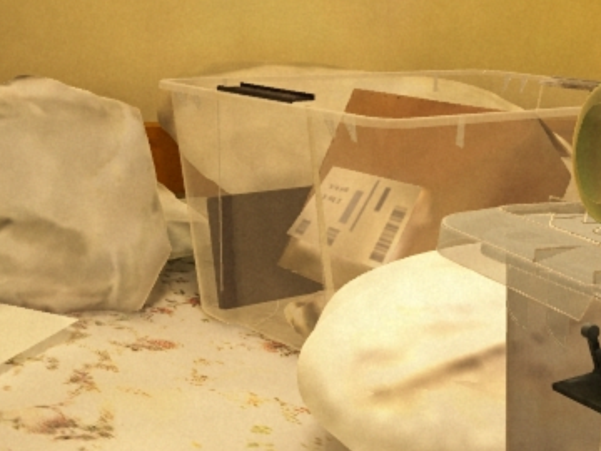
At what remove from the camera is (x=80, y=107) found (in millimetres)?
1190

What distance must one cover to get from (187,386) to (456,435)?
18.48 inches

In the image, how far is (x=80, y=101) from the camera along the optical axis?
1.19m

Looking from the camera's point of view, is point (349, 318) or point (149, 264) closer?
point (349, 318)

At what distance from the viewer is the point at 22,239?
1.18 m

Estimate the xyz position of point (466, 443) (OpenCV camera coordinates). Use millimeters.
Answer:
(93, 122, 613)

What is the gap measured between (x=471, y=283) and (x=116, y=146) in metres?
0.60

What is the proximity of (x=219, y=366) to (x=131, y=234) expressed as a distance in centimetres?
20.6

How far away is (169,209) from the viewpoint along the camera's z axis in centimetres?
146.2

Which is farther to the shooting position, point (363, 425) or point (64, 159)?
point (64, 159)

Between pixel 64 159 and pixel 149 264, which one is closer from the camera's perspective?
pixel 64 159

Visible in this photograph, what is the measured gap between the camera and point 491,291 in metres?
0.70

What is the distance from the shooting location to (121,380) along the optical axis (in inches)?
40.83

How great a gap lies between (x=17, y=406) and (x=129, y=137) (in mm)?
379

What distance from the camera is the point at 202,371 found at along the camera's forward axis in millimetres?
1095

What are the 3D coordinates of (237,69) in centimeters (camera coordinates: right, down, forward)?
(-9.8, -24.7, 176.1)

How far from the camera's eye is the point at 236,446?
888 mm
